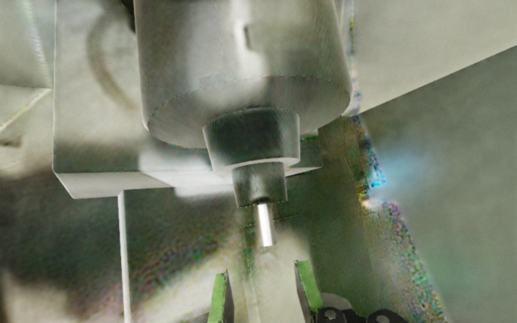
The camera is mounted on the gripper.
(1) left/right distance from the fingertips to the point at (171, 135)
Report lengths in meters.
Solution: Looks like 0.070 m to the left.
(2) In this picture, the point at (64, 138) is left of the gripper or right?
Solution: That's left.
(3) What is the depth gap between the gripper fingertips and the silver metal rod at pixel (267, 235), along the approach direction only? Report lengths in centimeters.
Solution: It's 4.8 cm.
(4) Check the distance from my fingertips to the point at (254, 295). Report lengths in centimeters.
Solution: Roughly 28.9 cm.
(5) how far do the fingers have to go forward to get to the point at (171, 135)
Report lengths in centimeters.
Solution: Roughly 8.7 cm.
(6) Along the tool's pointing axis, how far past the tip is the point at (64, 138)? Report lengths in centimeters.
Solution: 9.4 cm or so.
